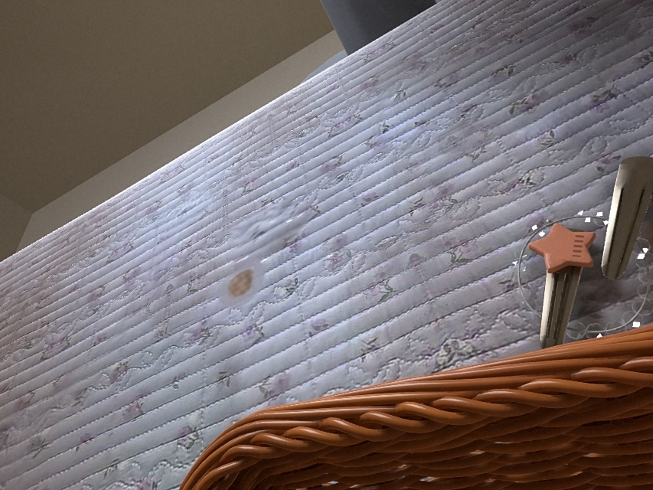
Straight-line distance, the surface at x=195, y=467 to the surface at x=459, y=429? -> around 0.086 m
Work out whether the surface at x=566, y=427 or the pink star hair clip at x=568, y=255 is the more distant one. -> the pink star hair clip at x=568, y=255
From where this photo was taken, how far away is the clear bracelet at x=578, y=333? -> around 0.162 m
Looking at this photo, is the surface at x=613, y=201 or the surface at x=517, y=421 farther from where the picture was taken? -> the surface at x=613, y=201
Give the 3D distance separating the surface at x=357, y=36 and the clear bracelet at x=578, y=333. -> around 0.671 m
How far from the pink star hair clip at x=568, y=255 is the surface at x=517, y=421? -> around 0.087 m
